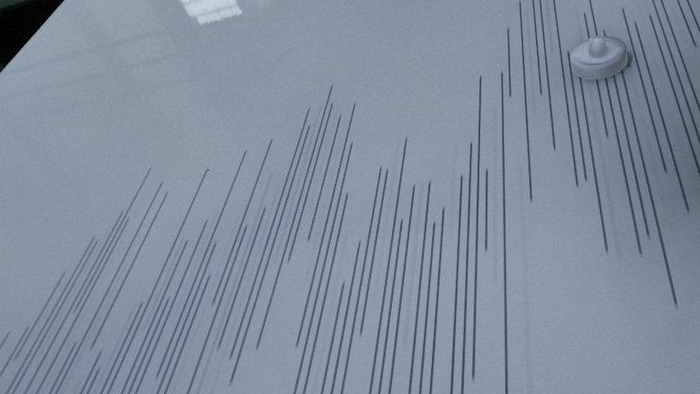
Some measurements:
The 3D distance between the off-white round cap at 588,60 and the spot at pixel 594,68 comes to 8 mm.
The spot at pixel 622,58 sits 350 mm from the camera.
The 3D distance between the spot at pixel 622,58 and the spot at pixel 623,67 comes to 6 mm.
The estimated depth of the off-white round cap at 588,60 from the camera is 357 mm.
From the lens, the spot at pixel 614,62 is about 349 mm away.
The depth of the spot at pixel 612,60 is 349 mm.
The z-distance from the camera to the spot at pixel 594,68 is 352 mm.
